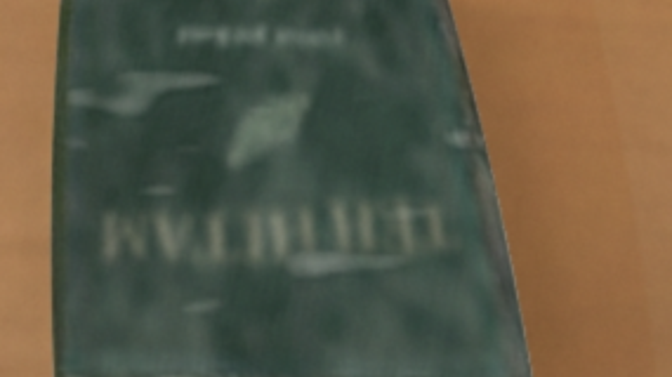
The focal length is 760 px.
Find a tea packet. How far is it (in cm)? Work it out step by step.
Position in the image: (213, 210)
Endpoints: (52, 161), (487, 151)
Size in pixels = sqrt((487 - 52)^2 + (161 - 151)^2) = 435 px
True size: about 5.0 cm
Distance = focal length * true size / size in pixels = 760 * 5.0 / 435 = 8.7 cm
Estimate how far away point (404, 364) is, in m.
0.079
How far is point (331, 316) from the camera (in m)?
0.080
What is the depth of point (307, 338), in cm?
7.9
